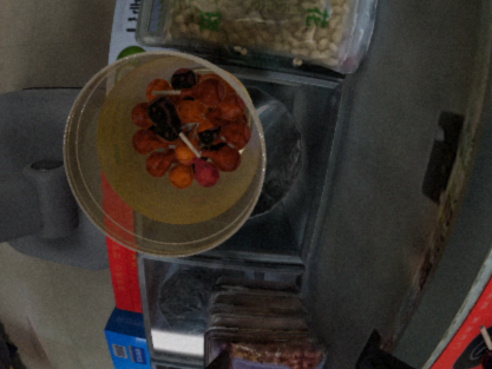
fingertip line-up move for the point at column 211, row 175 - Left 7 cm; up 5 cm.
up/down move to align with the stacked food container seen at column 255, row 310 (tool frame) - Down 14 cm.
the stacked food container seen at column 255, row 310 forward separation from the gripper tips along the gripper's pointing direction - 32 cm.
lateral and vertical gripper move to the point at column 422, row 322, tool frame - Right 9 cm; down 4 cm.
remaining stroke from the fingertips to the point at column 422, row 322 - 9 cm.
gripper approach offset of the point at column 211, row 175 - 20 cm.
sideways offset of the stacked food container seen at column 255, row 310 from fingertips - Left 3 cm.
